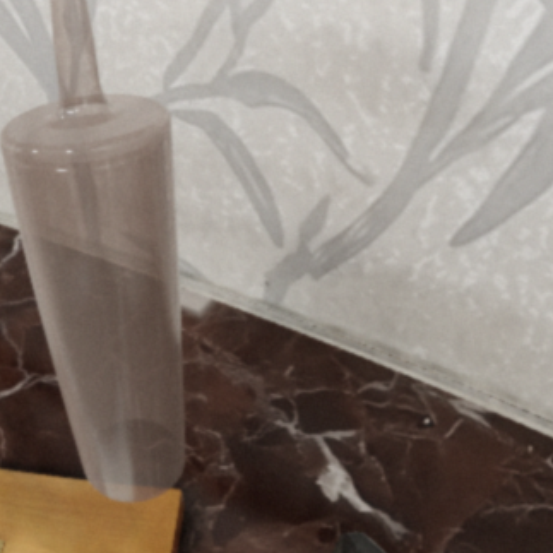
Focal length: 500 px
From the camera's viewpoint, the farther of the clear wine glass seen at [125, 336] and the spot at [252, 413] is the spot at [252, 413].
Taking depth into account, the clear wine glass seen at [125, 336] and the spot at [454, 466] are 25.3 cm apart.
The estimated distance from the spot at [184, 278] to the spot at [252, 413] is 17.7 cm.
